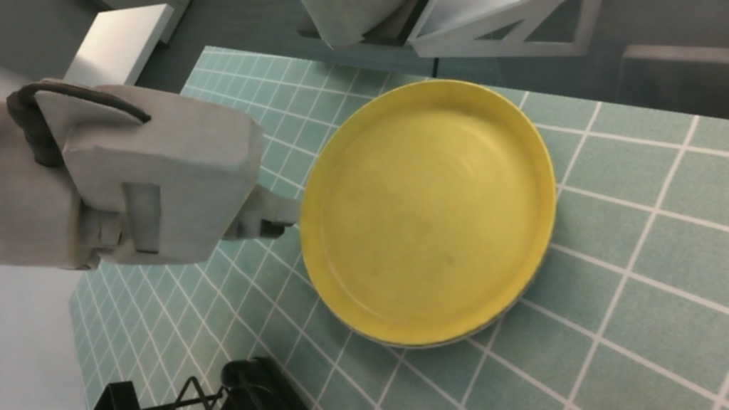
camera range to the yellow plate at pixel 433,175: 0.23 metres
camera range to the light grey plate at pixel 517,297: 0.17 metres
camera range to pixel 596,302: 0.18 metres
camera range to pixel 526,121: 0.19 metres
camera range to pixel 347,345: 0.26 metres
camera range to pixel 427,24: 0.35 metres
